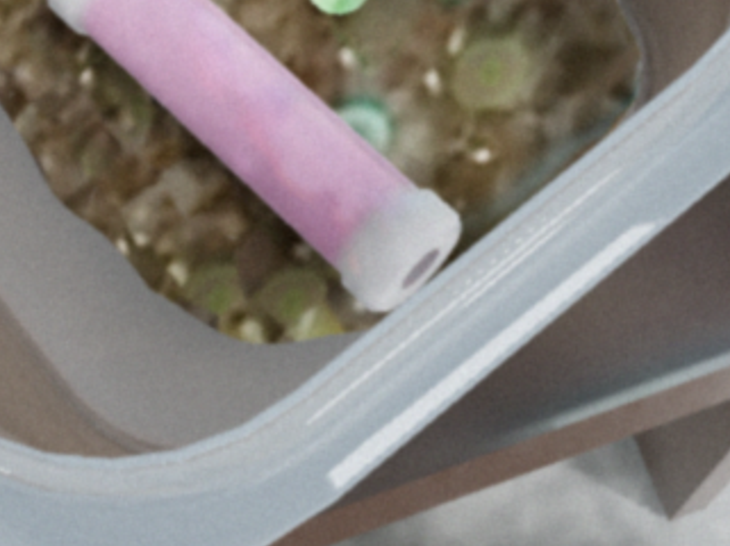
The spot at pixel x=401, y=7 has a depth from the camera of 18.3 cm.
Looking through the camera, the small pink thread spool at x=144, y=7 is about 17.0 cm away.
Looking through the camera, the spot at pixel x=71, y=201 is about 17.9 cm away.
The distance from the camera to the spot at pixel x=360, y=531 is 19.7 cm.
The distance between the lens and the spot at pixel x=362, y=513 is 18.4 cm.
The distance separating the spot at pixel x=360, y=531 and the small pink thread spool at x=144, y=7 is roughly 7.3 cm.
